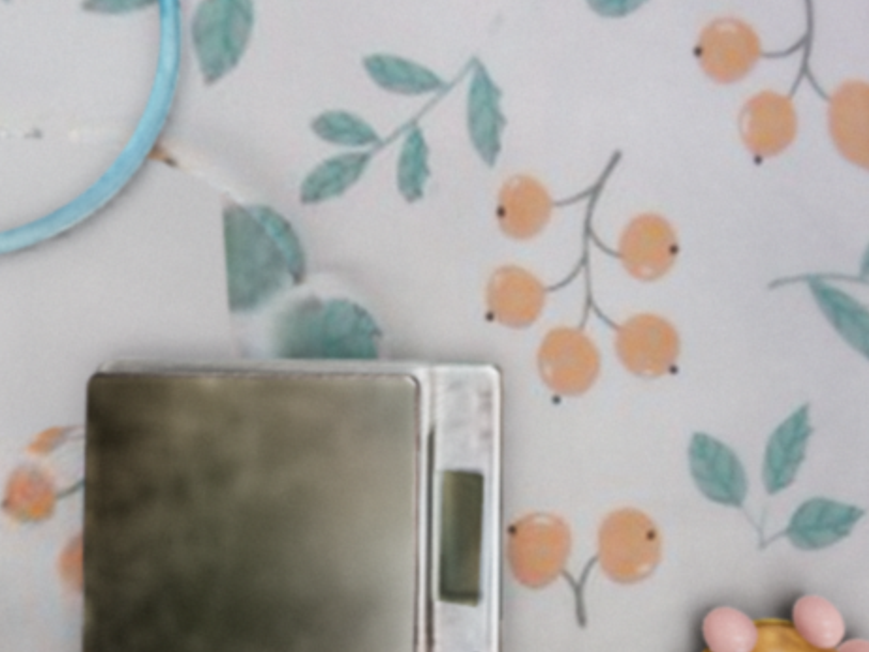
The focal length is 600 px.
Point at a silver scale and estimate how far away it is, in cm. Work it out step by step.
Pixel: (221, 478)
Edge pixels: (83, 532), (503, 535)
Apparent size = √((503 - 83)² + (535 - 532)²) = 420 px
Real size ≈ 12.5 cm
Distance = focal length × real size / apparent size = 600 × 12.5 / 420 = 17.9 cm
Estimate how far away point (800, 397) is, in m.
0.192
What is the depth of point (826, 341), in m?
0.192
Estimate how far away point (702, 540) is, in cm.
19.1
